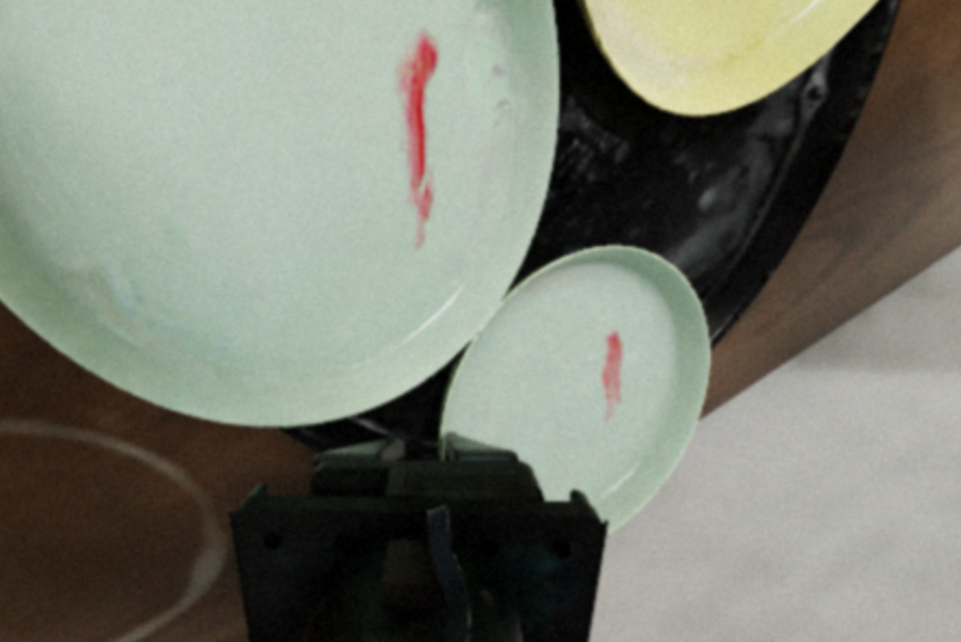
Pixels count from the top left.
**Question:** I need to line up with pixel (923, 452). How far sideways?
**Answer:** right by 14.1 inches

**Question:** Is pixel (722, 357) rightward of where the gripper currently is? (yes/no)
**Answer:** yes

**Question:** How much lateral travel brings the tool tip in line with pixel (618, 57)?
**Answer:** right by 3.2 inches

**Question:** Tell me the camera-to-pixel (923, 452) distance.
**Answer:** 12.3 inches

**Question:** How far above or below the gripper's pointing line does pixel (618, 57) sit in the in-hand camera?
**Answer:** up by 6.7 inches

